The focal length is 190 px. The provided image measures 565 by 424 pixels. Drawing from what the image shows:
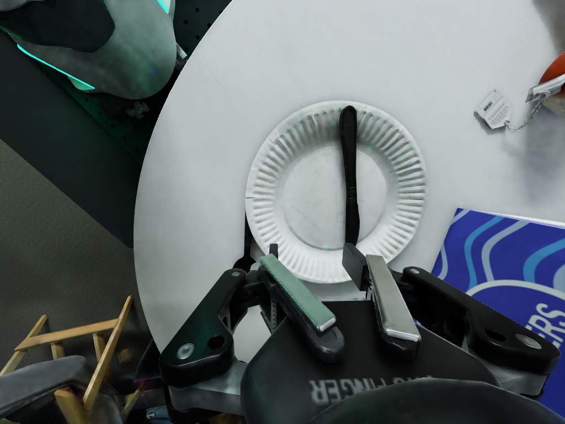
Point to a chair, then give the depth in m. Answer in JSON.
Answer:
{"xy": [39, 388], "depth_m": 0.919}

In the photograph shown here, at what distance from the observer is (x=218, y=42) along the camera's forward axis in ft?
0.657

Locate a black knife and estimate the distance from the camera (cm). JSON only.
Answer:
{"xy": [348, 117], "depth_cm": 20.8}

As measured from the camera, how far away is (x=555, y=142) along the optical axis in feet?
0.799

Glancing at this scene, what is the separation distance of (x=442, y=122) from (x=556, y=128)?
0.511ft

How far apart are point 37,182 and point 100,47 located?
174.0 centimetres

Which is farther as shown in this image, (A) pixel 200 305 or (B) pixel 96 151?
(B) pixel 96 151

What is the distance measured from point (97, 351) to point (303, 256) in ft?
6.192

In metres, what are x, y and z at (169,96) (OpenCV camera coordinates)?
(-0.128, -0.130, 0.210)

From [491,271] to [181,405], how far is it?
1.003 feet

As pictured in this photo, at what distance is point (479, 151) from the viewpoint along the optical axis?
24.1 cm

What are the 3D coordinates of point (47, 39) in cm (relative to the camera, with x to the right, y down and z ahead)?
(-20.9, -15.3, 16.5)

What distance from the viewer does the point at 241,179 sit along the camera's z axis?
235 millimetres

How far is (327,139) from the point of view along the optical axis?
8.87 inches

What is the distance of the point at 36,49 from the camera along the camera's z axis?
7.46 inches

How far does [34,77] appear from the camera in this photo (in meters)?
0.306

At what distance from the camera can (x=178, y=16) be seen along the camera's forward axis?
0.286 m

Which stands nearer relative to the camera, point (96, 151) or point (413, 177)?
point (413, 177)
